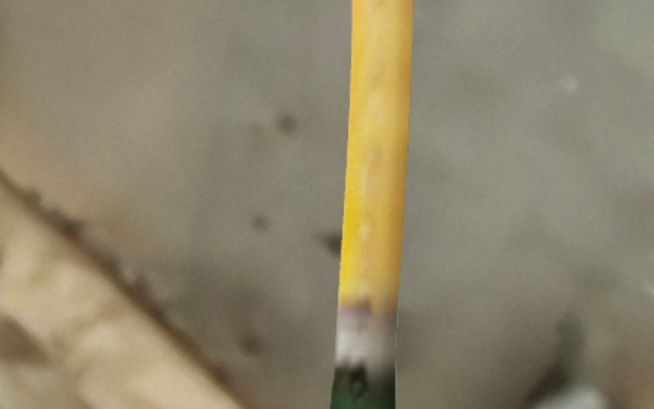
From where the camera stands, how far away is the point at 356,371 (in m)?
0.10

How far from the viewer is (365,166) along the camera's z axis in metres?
0.10

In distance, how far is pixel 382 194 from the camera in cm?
10.2

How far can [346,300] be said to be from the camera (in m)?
0.10

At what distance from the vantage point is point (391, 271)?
0.10 m

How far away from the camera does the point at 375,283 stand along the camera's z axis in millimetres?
100

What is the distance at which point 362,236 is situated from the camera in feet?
0.33

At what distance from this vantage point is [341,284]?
103 mm

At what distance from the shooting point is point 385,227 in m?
0.10
